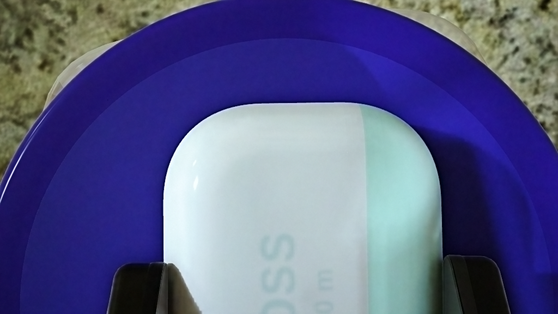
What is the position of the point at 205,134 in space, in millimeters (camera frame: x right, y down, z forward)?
(-11, -3, 100)

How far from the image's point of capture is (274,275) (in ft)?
0.317

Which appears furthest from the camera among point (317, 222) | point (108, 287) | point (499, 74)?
point (499, 74)

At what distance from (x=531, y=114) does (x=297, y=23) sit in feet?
0.149

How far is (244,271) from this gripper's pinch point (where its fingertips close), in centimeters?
1.5

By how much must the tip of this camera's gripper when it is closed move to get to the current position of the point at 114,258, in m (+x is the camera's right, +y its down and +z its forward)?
(-0.034, -0.002, 0.010)

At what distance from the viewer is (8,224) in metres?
0.119

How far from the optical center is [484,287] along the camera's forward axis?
94mm

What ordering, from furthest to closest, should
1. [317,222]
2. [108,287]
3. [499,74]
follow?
[499,74] > [108,287] > [317,222]

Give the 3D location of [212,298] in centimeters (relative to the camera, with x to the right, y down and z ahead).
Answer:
(-1.0, 2.1, 9.7)

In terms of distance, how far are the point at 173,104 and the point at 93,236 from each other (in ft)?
0.091

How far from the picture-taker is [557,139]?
11.50 inches

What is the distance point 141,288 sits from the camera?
0.094 m

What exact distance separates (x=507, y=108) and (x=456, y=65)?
0.039 ft

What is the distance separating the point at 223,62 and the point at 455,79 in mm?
42

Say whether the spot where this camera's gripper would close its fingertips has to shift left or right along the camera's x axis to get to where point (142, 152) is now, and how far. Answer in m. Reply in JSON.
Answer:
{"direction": "left", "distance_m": 0.029}

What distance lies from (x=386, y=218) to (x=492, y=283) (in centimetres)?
1.8

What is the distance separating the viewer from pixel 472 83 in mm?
119

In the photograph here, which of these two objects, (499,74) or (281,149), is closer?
(281,149)

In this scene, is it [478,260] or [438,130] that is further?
[438,130]

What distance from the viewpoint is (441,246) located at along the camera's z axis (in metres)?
0.102

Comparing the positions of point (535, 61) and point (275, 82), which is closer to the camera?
point (275, 82)

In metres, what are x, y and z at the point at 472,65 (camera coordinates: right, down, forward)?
(0.035, -0.017, 0.120)

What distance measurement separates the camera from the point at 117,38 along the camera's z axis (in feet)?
0.969

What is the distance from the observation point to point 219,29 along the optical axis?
12.0 centimetres

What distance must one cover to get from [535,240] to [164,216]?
0.216 ft
